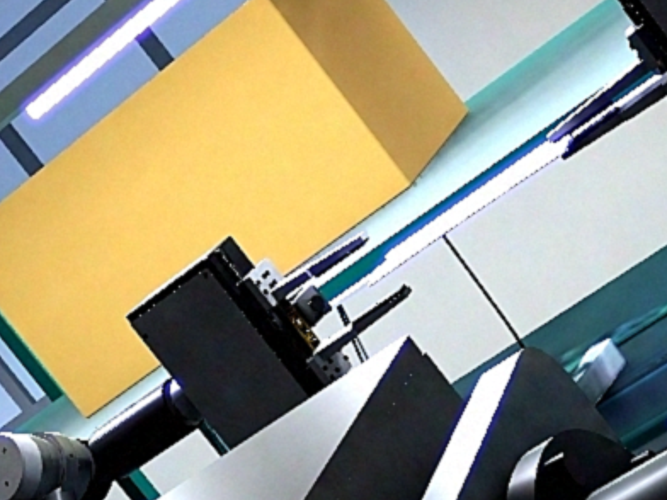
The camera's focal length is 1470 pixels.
[request] Are the camera and the point at (x=191, y=60) separated by more than 78 cm?
A. Yes
B. No
[reply] A.
[request] What depth does the camera see the yellow cardboard box at (x=312, y=106) at?
A. 71.4 cm
B. 154.9 cm
C. 32.9 cm
[reply] B.
[request] Give the 3D distance separating the point at (x=535, y=385) and the point at (x=147, y=327).
A. 94.5 cm
B. 63.1 cm
[reply] B.
[request] From where this photo was taken, how far away is the point at (x=123, y=468)?
A. 108.2 cm
B. 72.8 cm
[reply] A.
